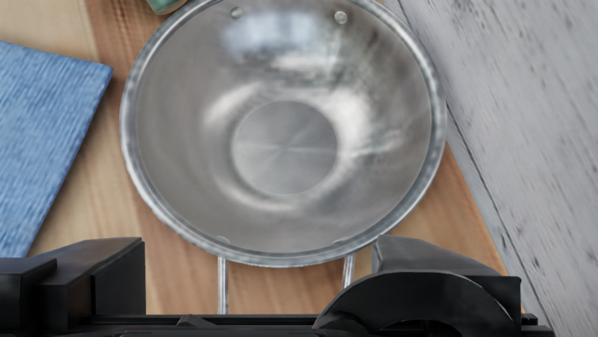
The distance from the silver metal pan near (226, 102) to the spot at pixel (27, 310) is 13.1cm.
In the comparison between the silver metal pan near (226, 102) and the spot at pixel (357, 281), the closer to the camera is the spot at pixel (357, 281).
In the real scene, the spot at pixel (222, 216) and the spot at pixel (357, 281) are separated by 11.2cm, point to point.
Looking through the camera, the spot at pixel (193, 81) is about 20.9cm away.
From where the picture was taken, the spot at pixel (27, 310) is about 9.5cm away.
From the spot at pixel (361, 15) to the spot at pixel (396, 327) it is 12.9cm.
